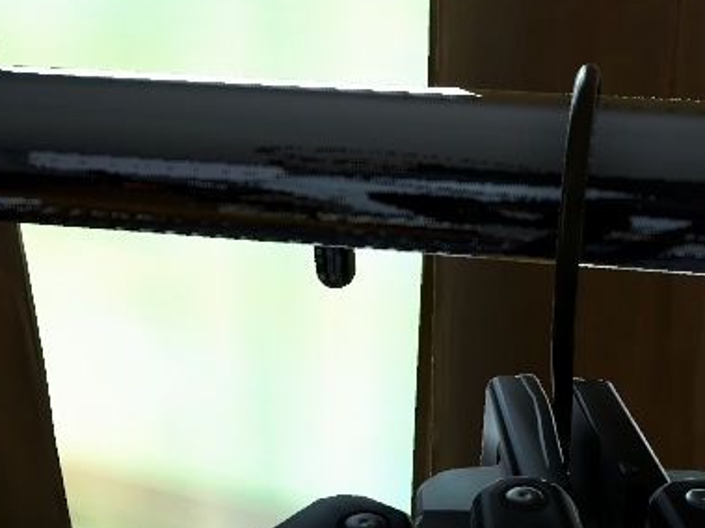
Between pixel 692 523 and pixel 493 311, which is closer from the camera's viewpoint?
pixel 692 523

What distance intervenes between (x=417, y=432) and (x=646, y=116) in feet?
2.841

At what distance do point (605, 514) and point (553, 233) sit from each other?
3.8cm

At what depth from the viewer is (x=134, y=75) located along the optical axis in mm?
154

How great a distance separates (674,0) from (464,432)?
36.8cm

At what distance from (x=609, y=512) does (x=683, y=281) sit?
79.8 cm

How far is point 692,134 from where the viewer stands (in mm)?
132

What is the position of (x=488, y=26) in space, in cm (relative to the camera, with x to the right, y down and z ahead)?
(9.4, -16.3, 75.6)

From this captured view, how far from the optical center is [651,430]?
951mm

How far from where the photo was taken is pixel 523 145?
13.6cm

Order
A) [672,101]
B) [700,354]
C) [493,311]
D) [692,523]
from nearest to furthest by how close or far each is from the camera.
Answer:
1. [692,523]
2. [672,101]
3. [493,311]
4. [700,354]

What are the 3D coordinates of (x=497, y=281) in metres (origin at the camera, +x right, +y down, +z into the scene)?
(0.112, 0.014, 0.836)

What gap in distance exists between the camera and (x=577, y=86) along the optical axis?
0.136 m

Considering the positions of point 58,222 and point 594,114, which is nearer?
point 594,114

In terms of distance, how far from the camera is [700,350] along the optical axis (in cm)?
89.9

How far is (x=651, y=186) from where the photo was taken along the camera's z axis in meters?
0.132

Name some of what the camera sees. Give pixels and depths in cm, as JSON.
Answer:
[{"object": "clothes rack", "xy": [263, 179], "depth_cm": 14.4}, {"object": "hanger", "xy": [571, 203], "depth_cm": 12.8}]

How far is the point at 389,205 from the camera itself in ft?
0.462
